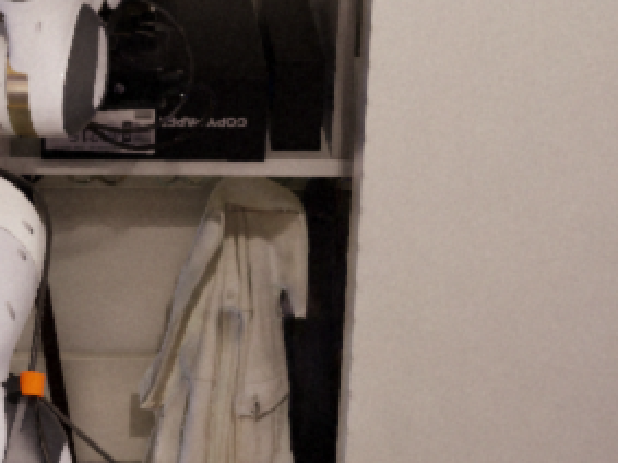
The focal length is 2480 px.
[INFO] greater camera distance (point column 57, row 350, point column 581, row 5): Point column 57, row 350
[INFO] point column 341, row 138 distance to camera: 8.2 ft
[INFO] point column 398, row 167 depth from viewpoint: 7.2 ft
